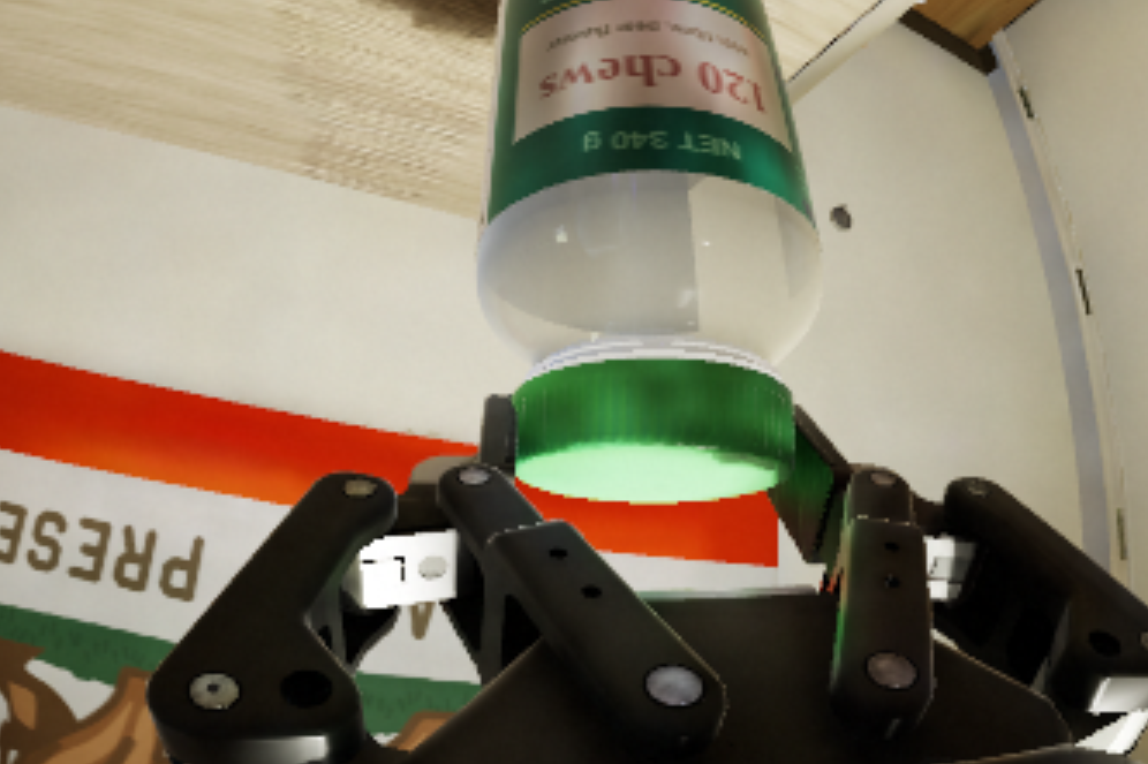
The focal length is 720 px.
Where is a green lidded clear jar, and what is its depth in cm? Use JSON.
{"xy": [707, 205], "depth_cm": 13.4}
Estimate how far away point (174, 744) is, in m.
0.061
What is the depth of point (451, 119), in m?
0.369
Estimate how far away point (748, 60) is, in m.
0.159
